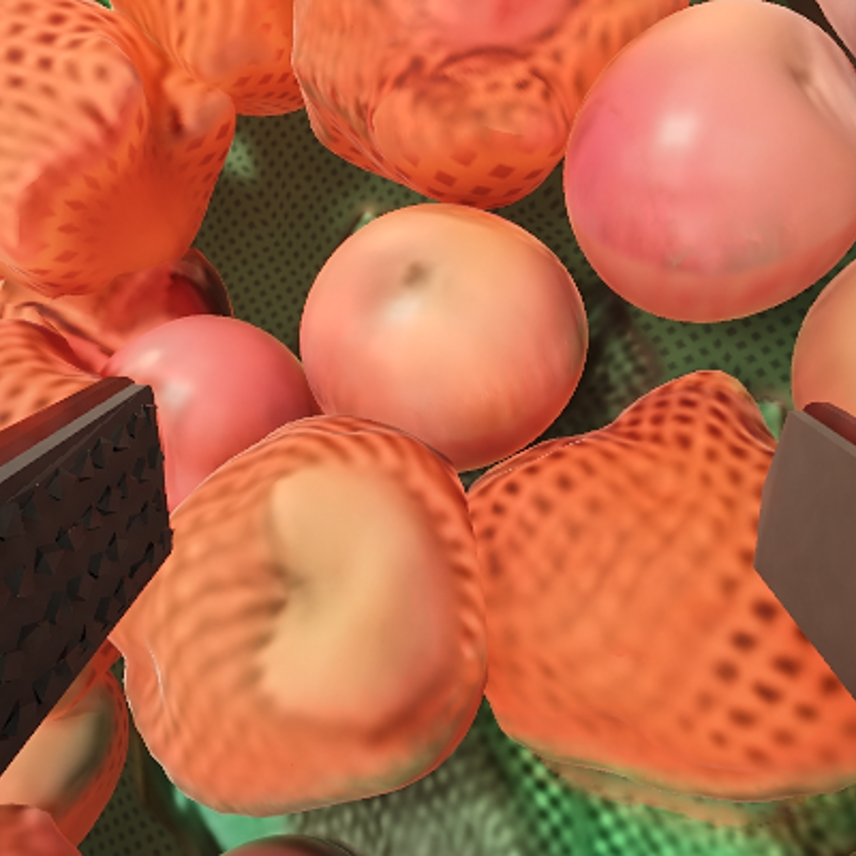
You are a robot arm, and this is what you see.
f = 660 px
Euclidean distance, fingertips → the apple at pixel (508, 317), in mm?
89 mm
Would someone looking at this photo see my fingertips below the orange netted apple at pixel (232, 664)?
no
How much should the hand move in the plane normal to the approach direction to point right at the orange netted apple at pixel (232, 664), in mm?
left by 49 mm, down by 55 mm
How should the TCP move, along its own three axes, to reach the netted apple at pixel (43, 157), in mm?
left by 105 mm, up by 44 mm, forward by 98 mm
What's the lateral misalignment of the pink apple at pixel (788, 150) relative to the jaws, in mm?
right by 69 mm
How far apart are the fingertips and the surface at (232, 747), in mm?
87 mm
